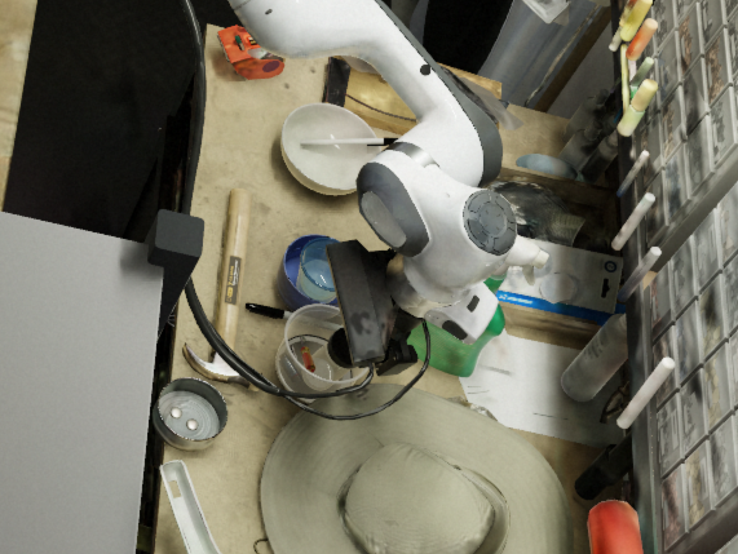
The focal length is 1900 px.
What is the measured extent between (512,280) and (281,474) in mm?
469

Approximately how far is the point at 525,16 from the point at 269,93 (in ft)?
2.295

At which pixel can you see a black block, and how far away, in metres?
[337, 91], 2.643 metres

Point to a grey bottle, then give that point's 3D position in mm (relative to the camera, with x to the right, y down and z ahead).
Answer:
[587, 372], at (284, 124, 2475)

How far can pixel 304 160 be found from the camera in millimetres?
2576

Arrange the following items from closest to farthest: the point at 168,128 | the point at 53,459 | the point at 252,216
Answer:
the point at 53,459, the point at 252,216, the point at 168,128

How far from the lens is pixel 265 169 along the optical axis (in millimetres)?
2552

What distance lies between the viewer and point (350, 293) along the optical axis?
6.877 ft

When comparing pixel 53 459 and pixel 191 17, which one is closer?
pixel 53 459

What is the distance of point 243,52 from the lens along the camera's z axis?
8.463 feet

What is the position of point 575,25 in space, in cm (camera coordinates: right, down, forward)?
(34.5, -42.1, 317.7)

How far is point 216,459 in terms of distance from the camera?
2.282 meters

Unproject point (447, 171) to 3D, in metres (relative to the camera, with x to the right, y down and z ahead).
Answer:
(0.084, -0.113, 2.030)

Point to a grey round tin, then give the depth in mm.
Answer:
(210, 411), 2311 mm

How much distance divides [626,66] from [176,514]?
0.710 meters

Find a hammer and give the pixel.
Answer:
[235, 274]

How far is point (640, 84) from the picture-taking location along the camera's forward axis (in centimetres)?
207.5

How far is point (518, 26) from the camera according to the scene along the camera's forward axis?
3.197 metres

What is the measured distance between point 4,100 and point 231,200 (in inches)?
14.85

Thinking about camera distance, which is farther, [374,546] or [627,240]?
[374,546]

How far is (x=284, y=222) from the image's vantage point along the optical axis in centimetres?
251.5
